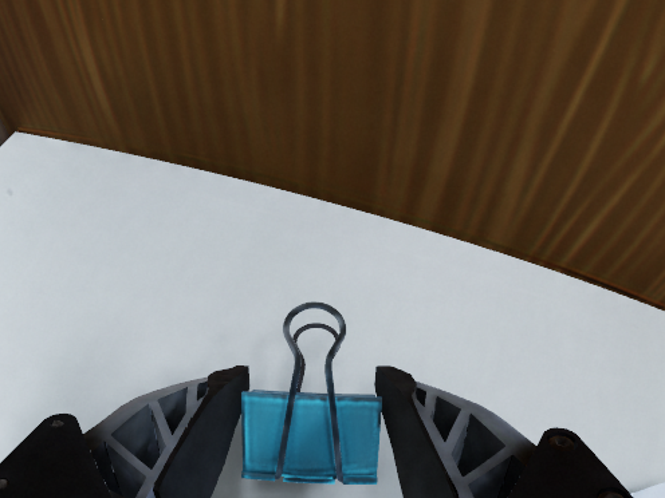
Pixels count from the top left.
**Range to the point at (109, 431) in cm? Just the number.**
6.4

**Depth reading at the teal binder clip seen at (322, 455) in cm? Just the number.**
10.5

**Quick one: the point at (498, 422) nearer the lens than the point at (219, 378)? Reply YES or NO.**
YES

